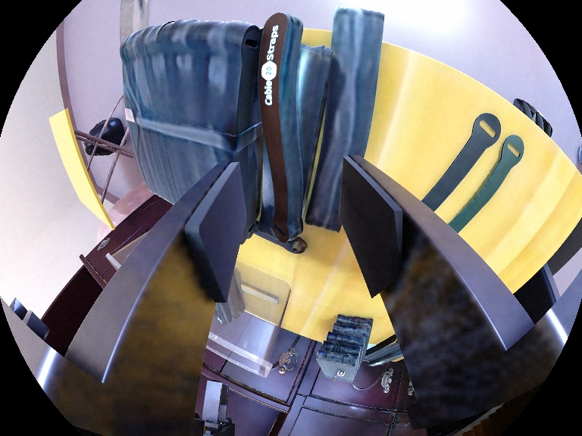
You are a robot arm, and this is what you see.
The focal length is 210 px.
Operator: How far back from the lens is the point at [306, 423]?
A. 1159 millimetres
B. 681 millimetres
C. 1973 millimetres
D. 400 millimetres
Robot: D
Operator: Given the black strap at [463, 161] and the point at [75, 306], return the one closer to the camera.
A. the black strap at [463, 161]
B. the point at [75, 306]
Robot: A
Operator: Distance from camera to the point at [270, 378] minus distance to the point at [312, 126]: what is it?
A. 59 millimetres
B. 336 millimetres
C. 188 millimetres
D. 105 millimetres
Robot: B
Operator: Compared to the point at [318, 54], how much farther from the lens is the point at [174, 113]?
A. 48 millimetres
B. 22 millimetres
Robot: B
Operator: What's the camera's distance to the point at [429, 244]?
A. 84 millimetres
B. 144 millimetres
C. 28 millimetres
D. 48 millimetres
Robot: C
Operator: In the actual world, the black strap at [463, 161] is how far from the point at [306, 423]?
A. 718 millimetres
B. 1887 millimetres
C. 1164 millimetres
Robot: A
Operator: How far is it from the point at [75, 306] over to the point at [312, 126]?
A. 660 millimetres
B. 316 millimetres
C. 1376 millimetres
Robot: C
